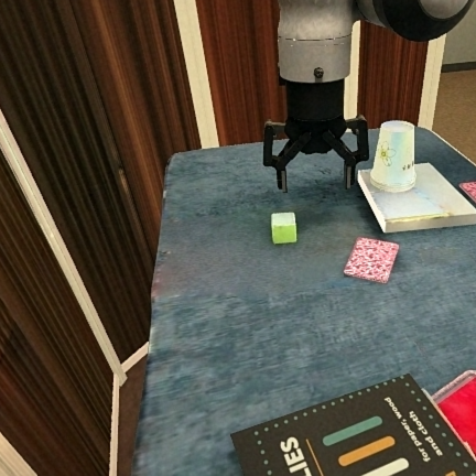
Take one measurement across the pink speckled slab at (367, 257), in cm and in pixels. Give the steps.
Real span ≈ 6.2 cm
Opposite edges: (351, 252), (392, 266)
Span in pixels = sqrt((392 - 351)^2 + (266 - 252)^2) = 43 px
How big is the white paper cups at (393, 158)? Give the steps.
Real span ≈ 10.9 cm
Opposite edges: (393, 121), (393, 184)
Span in pixels = 184 - 121 = 63 px
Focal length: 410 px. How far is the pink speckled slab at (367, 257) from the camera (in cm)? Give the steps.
Depth = focal length * real span / span in pixels = 410 * 6.2 / 43 = 59.1 cm
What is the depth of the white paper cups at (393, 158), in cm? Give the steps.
Depth = focal length * real span / span in pixels = 410 * 10.9 / 63 = 70.9 cm
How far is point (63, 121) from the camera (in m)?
0.923
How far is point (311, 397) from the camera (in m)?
0.418
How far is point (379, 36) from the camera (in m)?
1.398
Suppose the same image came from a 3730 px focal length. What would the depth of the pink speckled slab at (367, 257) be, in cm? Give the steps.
Depth = focal length * real span / span in pixels = 3730 * 6.2 / 43 = 537.8 cm
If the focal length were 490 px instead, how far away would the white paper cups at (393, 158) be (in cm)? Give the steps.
Depth = focal length * real span / span in pixels = 490 * 10.9 / 63 = 84.8 cm
